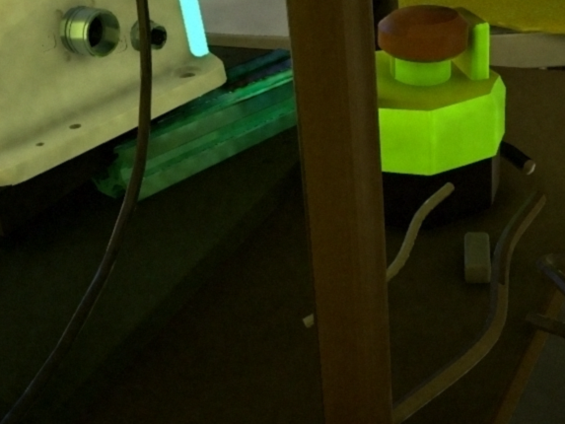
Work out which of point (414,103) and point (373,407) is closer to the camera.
point (373,407)
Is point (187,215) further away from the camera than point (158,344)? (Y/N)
Y.
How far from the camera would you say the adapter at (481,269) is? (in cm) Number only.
45.0
